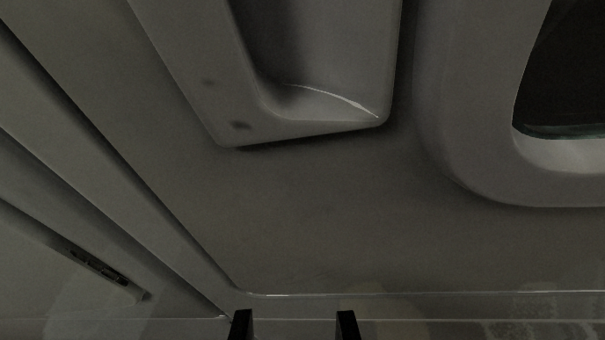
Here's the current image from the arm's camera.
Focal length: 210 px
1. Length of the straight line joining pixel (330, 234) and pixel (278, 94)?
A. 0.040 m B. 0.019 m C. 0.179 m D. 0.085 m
D
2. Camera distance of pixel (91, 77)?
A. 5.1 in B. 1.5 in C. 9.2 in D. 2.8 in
D
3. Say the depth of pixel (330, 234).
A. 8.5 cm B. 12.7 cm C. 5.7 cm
B
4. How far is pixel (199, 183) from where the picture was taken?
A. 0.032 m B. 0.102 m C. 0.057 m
B
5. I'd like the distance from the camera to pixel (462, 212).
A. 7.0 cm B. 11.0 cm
B
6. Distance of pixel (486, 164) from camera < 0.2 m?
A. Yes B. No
A
